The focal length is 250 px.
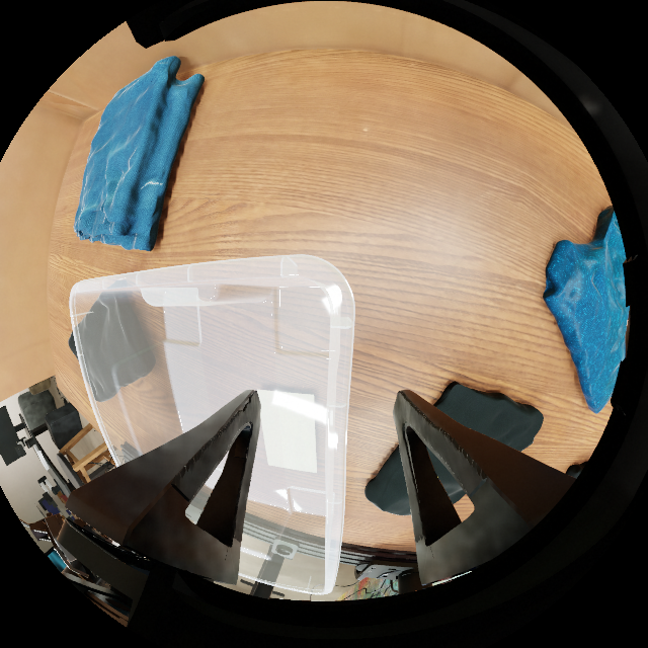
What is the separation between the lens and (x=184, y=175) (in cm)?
25.2

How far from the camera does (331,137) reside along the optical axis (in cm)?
21.6

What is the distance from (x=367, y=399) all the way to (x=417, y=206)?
21.0 centimetres

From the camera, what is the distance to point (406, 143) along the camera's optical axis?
20.4 centimetres

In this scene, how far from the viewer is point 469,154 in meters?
0.192

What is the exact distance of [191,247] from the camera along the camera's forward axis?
267 mm

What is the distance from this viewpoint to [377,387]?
0.849 ft

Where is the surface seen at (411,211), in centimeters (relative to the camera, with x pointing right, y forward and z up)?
(8.6, 21.9, 11.1)

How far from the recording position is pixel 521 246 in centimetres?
20.1

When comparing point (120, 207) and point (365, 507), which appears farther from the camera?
point (365, 507)

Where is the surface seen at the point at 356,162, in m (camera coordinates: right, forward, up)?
(0.034, 0.218, 0.166)

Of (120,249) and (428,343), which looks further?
(120,249)

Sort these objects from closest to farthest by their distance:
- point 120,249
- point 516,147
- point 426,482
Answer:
point 426,482
point 516,147
point 120,249

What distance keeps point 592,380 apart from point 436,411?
0.323 metres

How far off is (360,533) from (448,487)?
19.1 centimetres

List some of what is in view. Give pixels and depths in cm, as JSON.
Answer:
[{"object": "folded blue cloth", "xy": [163, 111], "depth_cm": 20.3}]

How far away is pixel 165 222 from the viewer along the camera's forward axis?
0.880 ft

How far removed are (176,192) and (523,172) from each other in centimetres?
42.9
